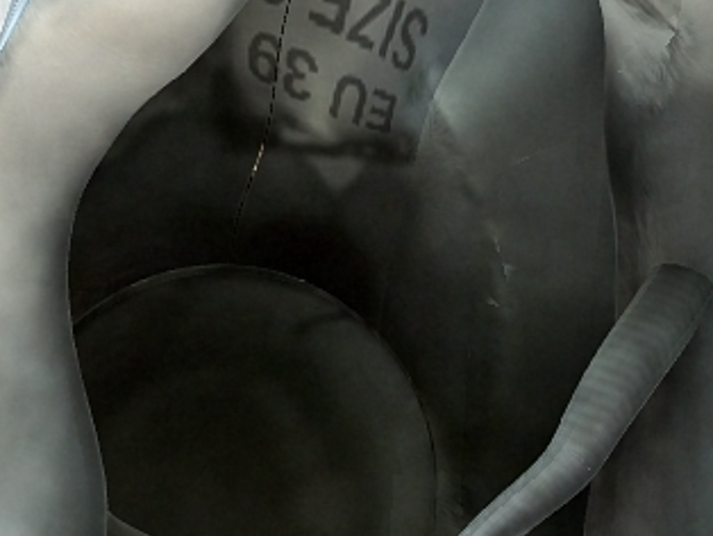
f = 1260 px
Depth ordering question: point (636, 253) in front of point (178, 189) relative to the camera? Yes
depth from camera for point (705, 212)
Report lengths in cm. Spell it out. Eleven centimetres
depth from camera for point (180, 94)
Report lengths in cm. Spell it out. Fifteen centimetres
If I'm looking through this camera, how far away is point (414, 273), in cm? Spell it out. Fifteen centimetres
Looking at this photo, what's the depth of point (382, 398), in cm? Spell it out. Fifteen centimetres
distance from camera to point (416, 219), in cm? Spell it out. Sixteen centimetres
Between point (382, 398) and point (705, 212), how far is it, in cm? Spell it out. Six centimetres
